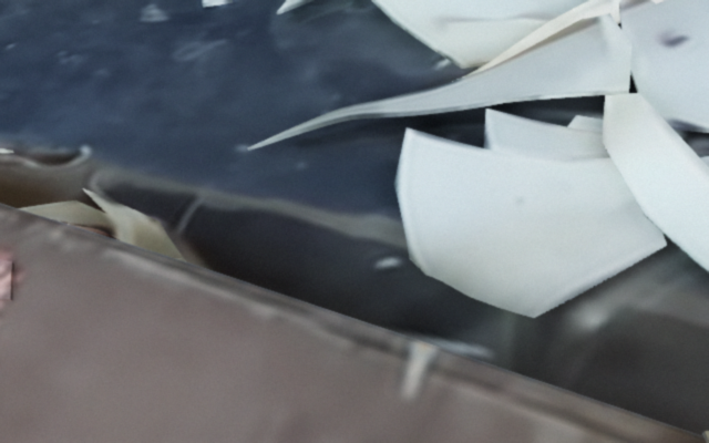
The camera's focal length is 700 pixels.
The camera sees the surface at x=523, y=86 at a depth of 226 mm.
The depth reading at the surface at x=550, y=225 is 198 mm.
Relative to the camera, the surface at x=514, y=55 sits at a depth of 241 mm.
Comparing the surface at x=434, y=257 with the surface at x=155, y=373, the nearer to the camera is the surface at x=155, y=373.
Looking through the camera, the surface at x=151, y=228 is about 215 mm away.
